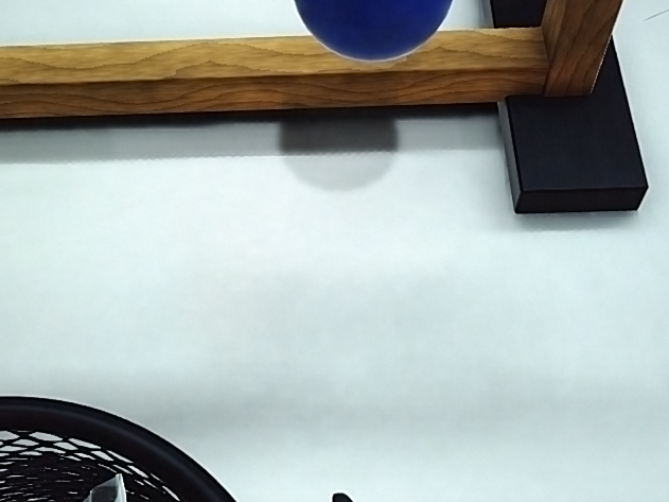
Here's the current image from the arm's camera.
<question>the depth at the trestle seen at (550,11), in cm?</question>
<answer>The trestle seen at (550,11) sits about 27.2 centimeters away.</answer>
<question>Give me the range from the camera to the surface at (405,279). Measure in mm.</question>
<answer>272 millimeters, roughly.</answer>
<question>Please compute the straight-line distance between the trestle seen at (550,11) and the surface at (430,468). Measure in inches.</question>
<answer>About 4.9 inches.</answer>
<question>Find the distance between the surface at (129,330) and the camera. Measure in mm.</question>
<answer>264 millimeters.</answer>
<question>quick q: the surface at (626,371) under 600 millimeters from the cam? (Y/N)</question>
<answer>Y</answer>
